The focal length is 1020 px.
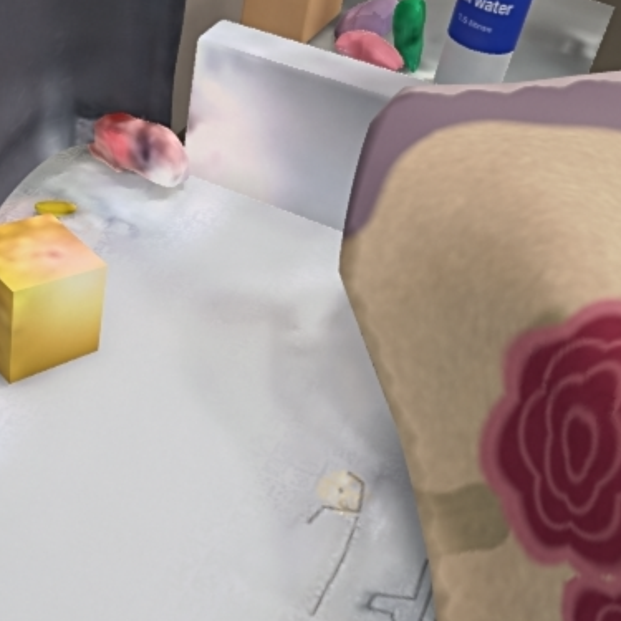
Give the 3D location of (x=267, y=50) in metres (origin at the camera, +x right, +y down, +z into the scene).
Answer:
(-0.045, -0.265, 1.066)

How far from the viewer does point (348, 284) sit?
2.686 feet

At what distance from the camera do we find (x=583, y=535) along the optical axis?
0.637 m

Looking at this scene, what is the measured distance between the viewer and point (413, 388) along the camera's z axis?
793 millimetres

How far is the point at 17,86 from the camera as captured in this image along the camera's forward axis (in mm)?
942

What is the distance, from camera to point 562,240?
725 millimetres

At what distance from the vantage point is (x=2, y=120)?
0.922m

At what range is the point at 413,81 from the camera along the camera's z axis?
1063 millimetres

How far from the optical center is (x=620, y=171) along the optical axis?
0.818 meters

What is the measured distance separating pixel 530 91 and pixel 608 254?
275 mm

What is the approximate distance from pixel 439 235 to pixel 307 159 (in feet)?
1.112

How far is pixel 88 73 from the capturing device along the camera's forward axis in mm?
1029

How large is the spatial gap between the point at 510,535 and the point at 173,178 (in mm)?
535

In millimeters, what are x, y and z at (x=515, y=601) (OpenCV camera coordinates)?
(136, 193, 675)

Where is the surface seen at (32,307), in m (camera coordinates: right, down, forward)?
(-0.219, -0.003, 0.791)

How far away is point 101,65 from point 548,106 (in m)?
0.439
